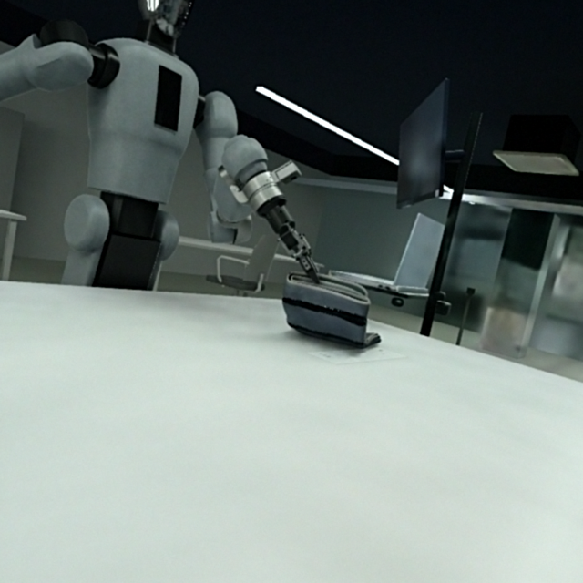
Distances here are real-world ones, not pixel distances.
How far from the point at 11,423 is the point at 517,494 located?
19.23 inches

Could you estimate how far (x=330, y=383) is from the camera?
2.623ft

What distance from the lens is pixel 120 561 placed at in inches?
11.83

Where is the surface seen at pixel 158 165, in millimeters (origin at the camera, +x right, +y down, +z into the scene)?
(-337, -320, 1298)

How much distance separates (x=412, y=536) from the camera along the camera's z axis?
39.6 cm

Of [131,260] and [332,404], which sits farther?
[131,260]

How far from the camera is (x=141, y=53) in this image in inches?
47.89

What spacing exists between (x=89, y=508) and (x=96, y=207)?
3.299ft

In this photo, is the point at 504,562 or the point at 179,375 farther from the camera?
the point at 179,375

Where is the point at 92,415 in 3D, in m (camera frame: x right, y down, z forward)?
(-0.193, 0.121, 0.495)

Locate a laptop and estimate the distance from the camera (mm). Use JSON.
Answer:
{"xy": [424, 250], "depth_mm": 1766}

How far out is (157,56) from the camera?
1245 millimetres

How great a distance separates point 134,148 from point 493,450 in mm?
1032

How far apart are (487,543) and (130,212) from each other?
1.119 m

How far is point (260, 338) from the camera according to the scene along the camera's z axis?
40.69 inches

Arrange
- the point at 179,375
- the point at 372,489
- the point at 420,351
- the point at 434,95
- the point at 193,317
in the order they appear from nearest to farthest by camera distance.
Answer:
the point at 372,489 → the point at 179,375 → the point at 193,317 → the point at 420,351 → the point at 434,95

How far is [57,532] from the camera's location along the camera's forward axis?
315mm

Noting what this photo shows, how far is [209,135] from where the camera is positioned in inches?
56.46

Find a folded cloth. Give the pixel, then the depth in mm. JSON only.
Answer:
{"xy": [354, 322], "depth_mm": 1028}
